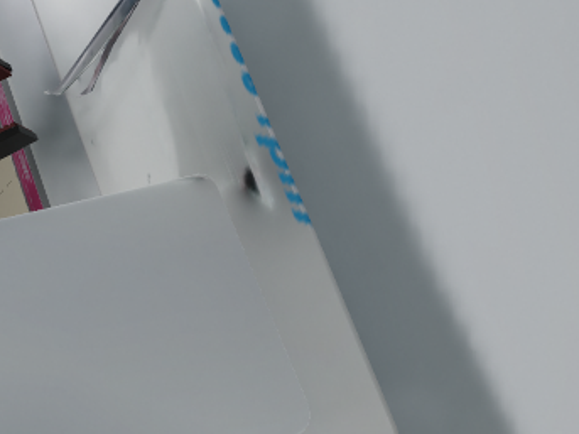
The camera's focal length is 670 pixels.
Input: Estimate the true distance between the spot at x=70, y=379 and the steel tweezers at pixel x=129, y=5. I need it in inches. Format: JSON
Output: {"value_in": 8}
Input: Please compare the steel tweezers at pixel x=129, y=5 and the spot at x=210, y=353 and say which is nearer to the camera. Format: JSON
Output: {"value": "spot at x=210, y=353"}
Input: Identify whichever of the spot at x=70, y=379 and the spot at x=235, y=347 lies farther from the camera. Format: JSON
Output: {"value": "spot at x=235, y=347"}
Input: Compute the depth of the spot at x=22, y=271 in camera coordinates. I need it in inches. Format: JSON
Output: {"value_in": 11}
